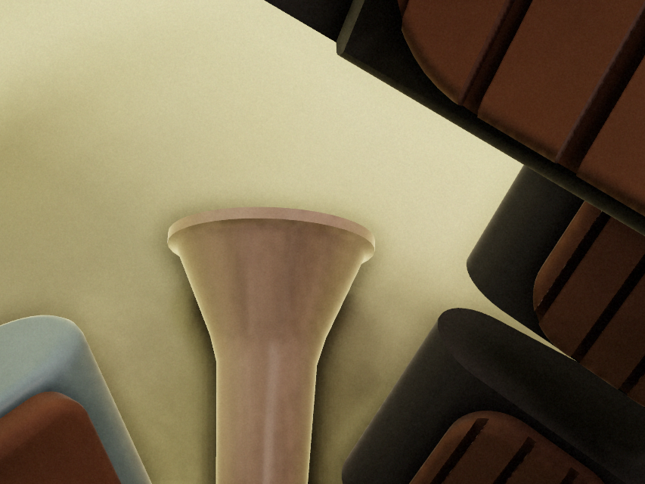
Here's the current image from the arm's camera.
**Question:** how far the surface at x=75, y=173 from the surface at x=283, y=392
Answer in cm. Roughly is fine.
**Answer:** 4 cm

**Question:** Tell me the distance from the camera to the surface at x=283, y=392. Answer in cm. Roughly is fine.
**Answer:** 9 cm

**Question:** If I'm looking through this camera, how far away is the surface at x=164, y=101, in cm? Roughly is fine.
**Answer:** 12 cm

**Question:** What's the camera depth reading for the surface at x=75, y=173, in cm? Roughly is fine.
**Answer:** 12 cm

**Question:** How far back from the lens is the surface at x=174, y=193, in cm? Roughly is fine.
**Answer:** 12 cm

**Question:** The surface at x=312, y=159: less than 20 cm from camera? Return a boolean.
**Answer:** true

